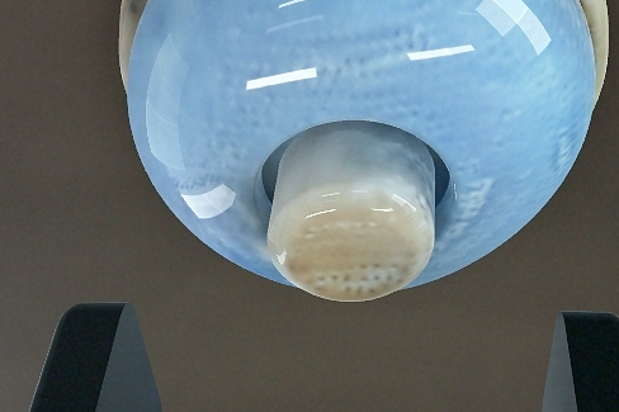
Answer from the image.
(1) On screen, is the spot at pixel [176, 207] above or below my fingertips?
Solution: Above.
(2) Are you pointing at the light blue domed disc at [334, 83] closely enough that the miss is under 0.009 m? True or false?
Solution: False.
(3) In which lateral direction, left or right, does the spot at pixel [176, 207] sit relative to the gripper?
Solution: left
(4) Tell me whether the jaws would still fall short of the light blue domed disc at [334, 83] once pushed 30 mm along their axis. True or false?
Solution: False.
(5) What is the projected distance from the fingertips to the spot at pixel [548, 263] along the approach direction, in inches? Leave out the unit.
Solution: 2
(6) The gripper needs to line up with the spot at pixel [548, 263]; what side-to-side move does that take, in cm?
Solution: 3 right
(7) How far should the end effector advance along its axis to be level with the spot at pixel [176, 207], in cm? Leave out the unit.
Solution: 2
